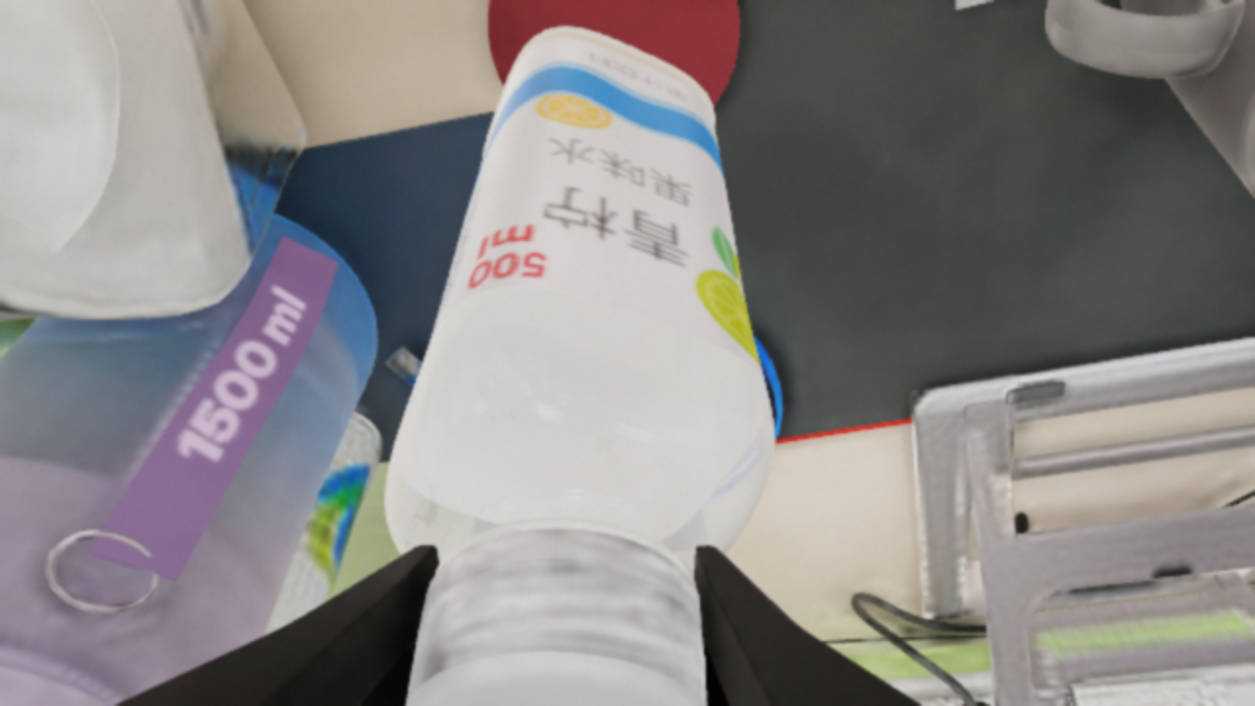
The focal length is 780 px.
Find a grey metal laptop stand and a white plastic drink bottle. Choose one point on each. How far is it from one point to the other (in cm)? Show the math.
Grey metal laptop stand: at (950, 426), depth ≈ 39.0 cm
White plastic drink bottle: at (655, 448), depth ≈ 10.9 cm
Gap across the image ≈ 15.9 cm
Depth gap = 39.0 - 10.9 = 28.1 cm
Straight-line distance = √(gap across the image² + depth gap²) = √(15.9² + 28.1²) = 32.3 cm
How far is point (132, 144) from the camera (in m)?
0.22
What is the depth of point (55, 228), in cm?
21.3
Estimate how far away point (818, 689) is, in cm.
6.7
